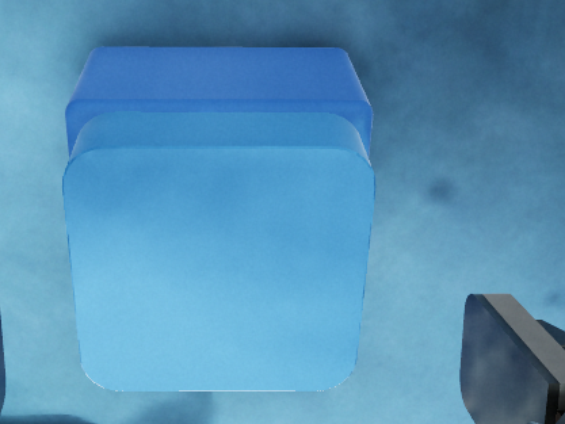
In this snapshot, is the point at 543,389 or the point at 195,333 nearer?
the point at 543,389

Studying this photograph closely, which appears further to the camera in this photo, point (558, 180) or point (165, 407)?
point (165, 407)

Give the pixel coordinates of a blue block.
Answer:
(249, 291)

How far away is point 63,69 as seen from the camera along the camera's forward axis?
195 mm

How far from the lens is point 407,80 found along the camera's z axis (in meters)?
0.204

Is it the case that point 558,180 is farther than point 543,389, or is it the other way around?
point 558,180

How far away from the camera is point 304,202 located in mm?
156

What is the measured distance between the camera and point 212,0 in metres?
0.190

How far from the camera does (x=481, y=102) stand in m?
0.208

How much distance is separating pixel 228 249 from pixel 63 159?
7.0 centimetres

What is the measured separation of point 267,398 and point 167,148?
12.8 centimetres

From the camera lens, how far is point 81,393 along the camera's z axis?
24.8cm

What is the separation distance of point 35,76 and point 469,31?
0.109m

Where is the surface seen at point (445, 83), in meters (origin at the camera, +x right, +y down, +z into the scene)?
(0.041, -0.033, 0.205)

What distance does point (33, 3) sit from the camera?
18.6 centimetres

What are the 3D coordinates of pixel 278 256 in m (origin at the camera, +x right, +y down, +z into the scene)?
(-0.001, 0.009, 0.162)

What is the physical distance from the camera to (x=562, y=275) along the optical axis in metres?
0.237

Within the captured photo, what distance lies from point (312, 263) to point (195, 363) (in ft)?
0.117
